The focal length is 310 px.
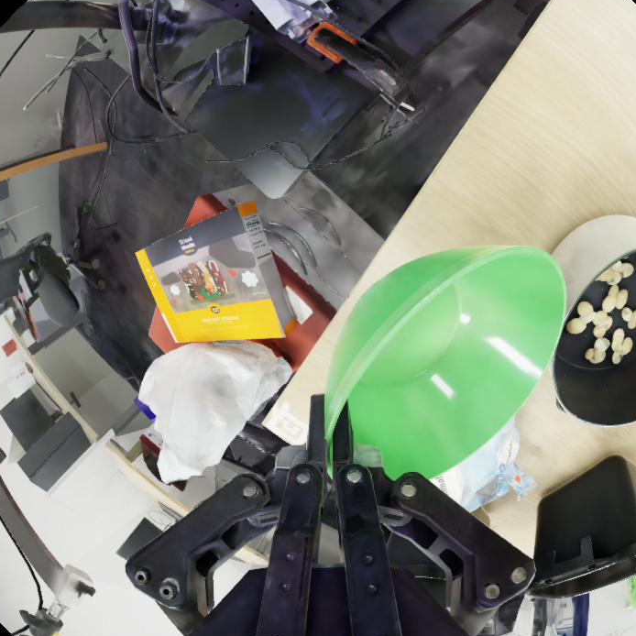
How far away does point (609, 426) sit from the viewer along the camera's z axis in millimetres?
163

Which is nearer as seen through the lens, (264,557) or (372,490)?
(372,490)

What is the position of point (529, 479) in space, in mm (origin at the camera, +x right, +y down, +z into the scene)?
(261, 200, 278)

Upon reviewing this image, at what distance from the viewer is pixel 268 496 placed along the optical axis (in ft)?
0.29

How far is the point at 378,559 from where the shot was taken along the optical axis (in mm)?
63

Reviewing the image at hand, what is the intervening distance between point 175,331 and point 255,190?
39.7 cm

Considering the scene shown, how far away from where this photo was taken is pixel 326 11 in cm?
16.2

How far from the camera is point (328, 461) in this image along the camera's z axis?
0.12 meters

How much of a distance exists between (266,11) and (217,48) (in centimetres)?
6.9

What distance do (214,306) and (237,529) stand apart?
21.69 inches

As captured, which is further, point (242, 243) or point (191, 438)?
point (191, 438)

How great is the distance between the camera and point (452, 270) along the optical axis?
93 mm

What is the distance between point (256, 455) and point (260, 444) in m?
0.14

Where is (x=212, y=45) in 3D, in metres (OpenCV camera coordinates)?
(-0.104, -0.260, 0.198)

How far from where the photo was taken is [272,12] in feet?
0.51

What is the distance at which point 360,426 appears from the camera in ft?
0.59

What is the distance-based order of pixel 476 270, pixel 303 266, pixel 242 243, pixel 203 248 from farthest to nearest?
pixel 303 266, pixel 203 248, pixel 242 243, pixel 476 270
